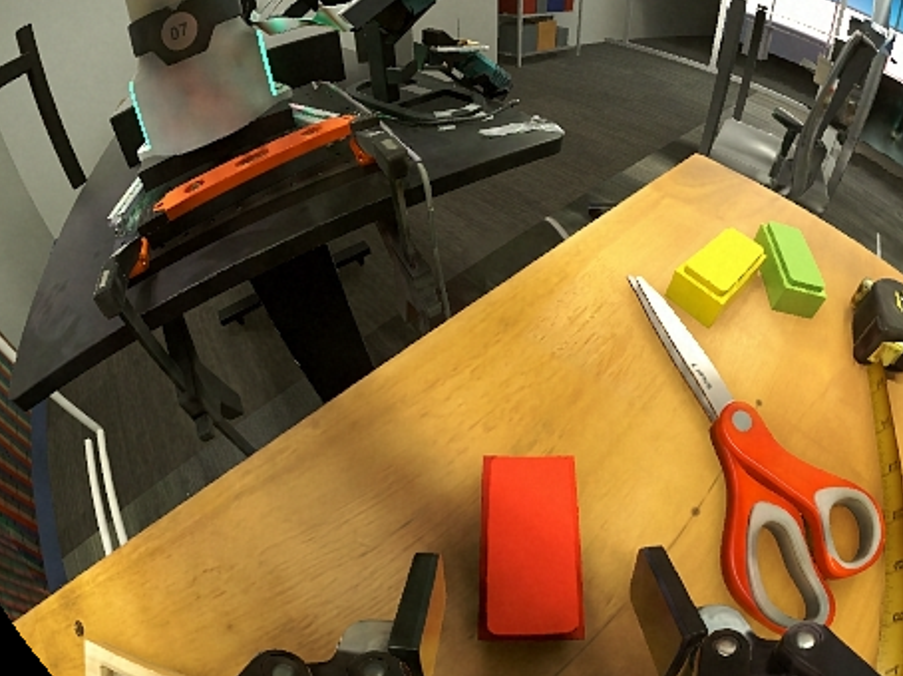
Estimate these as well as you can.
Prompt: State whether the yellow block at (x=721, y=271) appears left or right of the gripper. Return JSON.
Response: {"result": "right"}

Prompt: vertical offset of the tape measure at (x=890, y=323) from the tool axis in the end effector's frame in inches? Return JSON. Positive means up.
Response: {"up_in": 2.3}

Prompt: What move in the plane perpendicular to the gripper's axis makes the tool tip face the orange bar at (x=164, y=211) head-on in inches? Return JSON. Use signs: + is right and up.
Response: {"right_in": -10.7, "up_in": 5.0}

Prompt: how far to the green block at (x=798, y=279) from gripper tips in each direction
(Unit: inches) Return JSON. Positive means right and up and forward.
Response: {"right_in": 6.2, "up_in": 3.1, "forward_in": 3.7}

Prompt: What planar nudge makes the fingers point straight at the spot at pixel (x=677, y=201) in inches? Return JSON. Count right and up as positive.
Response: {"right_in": 4.7, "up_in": 5.0}

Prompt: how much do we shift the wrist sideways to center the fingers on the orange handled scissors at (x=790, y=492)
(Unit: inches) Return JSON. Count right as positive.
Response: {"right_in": 4.1}

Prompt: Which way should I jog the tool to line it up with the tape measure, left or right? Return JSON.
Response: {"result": "right"}

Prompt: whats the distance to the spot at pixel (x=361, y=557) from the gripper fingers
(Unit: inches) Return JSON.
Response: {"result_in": 2.6}

